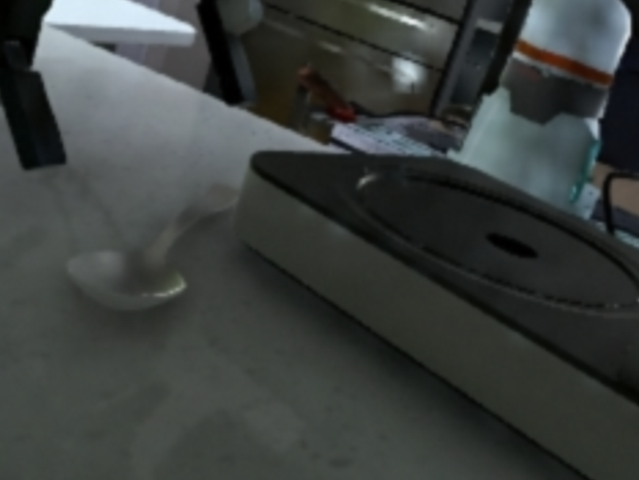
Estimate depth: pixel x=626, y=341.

About 26.4 cm

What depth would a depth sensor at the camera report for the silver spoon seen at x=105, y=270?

About 27.5 cm

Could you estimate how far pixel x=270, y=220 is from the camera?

About 31.3 cm

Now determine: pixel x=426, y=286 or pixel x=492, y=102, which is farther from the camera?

Pixel x=492, y=102

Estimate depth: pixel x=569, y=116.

About 88.1 cm

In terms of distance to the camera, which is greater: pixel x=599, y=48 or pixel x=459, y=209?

Pixel x=599, y=48

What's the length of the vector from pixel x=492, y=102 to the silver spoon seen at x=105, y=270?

About 73.2 cm

